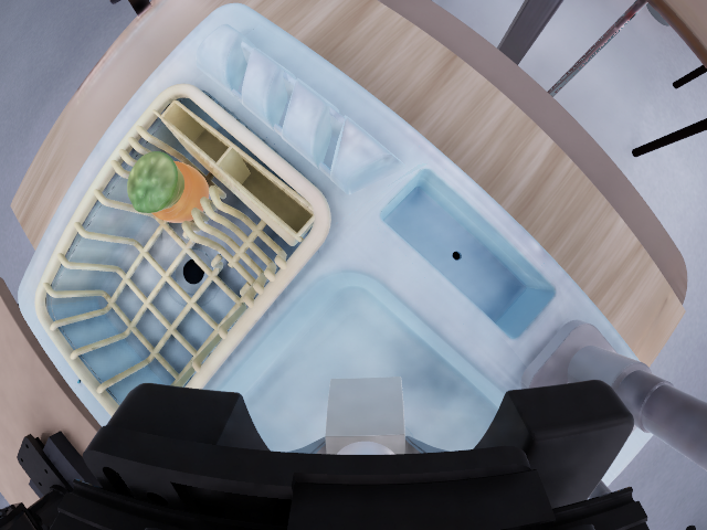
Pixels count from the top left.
* **the yellow dish rack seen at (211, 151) horizontal side vs hand:** left
* **tool tip to the orange green toy seen at (183, 190):** 15.9 cm
* **camera depth of the yellow dish rack:** 21.3 cm
* **wrist cam up-down from the tool axis to the yellow dish rack:** 11.4 cm up
